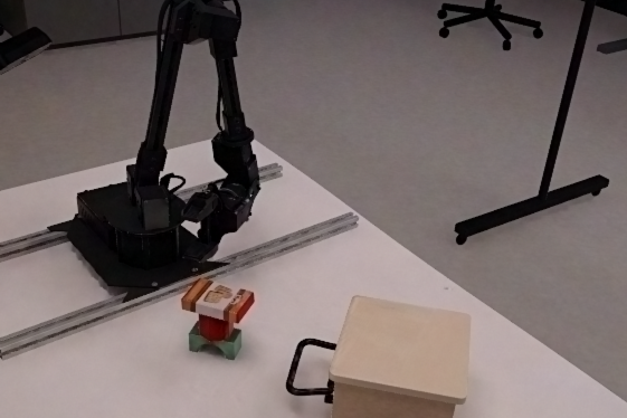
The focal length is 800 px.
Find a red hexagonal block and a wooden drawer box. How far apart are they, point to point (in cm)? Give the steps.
Red hexagonal block: at (212, 328), depth: about 97.9 cm
Wooden drawer box: at (416, 368), depth: about 87.1 cm
Gap in the image plane: about 24.5 cm
Depth gap = 97.9 - 87.1 = 10.8 cm
Total distance = sqrt(gap in the image plane^2 + depth gap^2) = sqrt(24.5^2 + 10.8^2) = 26.8 cm
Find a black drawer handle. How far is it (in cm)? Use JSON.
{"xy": [329, 389], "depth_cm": 91.5}
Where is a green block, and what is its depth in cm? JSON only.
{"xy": [197, 341], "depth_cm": 100.6}
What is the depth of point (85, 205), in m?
1.18
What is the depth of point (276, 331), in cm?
106.8
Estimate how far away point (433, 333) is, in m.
0.93
